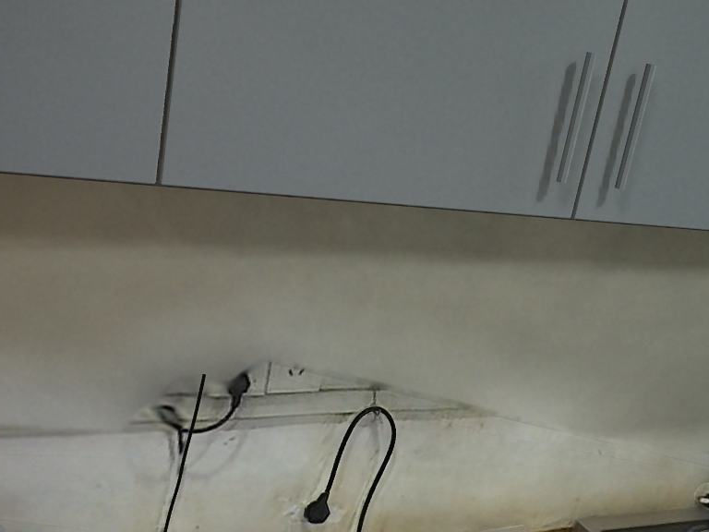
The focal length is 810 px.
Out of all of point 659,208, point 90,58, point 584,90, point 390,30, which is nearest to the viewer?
point 90,58

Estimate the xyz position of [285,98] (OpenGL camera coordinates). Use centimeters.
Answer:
(-6.0, 14.5, -69.6)

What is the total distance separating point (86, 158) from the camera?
638 millimetres

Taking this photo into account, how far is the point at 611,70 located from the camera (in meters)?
0.842

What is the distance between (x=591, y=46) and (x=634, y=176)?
6.32 inches

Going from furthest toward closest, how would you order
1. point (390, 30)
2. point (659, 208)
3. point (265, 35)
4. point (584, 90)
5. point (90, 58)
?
point (659, 208)
point (584, 90)
point (390, 30)
point (265, 35)
point (90, 58)

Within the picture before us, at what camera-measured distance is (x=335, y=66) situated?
70.8 centimetres

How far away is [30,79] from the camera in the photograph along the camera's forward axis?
60.3 centimetres

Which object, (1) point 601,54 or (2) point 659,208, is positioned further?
(2) point 659,208

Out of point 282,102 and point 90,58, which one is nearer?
point 90,58

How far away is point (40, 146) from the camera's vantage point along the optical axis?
0.620 metres

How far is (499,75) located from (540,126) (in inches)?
2.94

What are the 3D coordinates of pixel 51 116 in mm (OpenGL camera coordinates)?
(-236, 116, -617)

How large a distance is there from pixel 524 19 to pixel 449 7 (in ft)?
0.281

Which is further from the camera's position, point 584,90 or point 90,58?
point 584,90

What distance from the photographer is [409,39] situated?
2.399 feet

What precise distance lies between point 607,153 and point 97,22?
21.21 inches

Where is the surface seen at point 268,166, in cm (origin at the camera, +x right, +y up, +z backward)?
(-7.6, 8.7, -70.8)

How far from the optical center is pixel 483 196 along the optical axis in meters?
0.818

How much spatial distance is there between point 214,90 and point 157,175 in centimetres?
8.7

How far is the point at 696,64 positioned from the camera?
88.9 centimetres

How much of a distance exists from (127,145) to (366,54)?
22.5cm

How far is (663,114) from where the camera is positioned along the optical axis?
890 mm
